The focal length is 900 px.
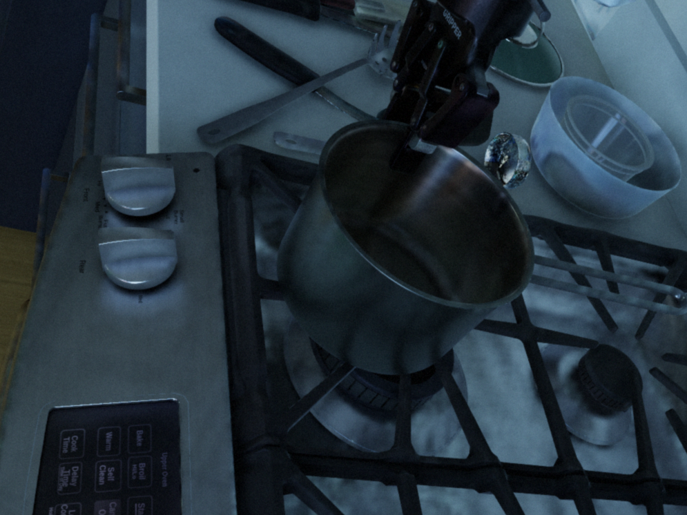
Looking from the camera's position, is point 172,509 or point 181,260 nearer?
point 172,509

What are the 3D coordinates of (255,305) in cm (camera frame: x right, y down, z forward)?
(-6.2, 3.4, 64.4)

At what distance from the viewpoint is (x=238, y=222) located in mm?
695

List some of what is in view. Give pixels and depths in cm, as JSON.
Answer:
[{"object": "range knob", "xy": [141, 258], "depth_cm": 64.4}, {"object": "steel pot", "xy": [422, 256], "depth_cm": 74.3}]

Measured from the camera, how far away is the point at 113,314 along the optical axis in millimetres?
631

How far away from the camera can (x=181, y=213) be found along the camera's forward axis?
0.696 meters

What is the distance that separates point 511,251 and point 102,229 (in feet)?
0.971

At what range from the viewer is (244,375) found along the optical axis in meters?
0.615

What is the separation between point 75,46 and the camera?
1460 millimetres

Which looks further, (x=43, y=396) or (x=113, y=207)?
(x=113, y=207)

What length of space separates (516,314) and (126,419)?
34.8 cm

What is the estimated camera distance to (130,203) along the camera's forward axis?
678 millimetres

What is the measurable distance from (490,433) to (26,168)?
3.832ft

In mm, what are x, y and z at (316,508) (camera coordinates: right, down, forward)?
(-17, 157, 567)

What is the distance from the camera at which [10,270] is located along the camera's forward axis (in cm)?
170.5

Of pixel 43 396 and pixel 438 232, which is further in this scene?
pixel 438 232

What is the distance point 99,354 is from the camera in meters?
0.609

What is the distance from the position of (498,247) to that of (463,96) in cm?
14.0
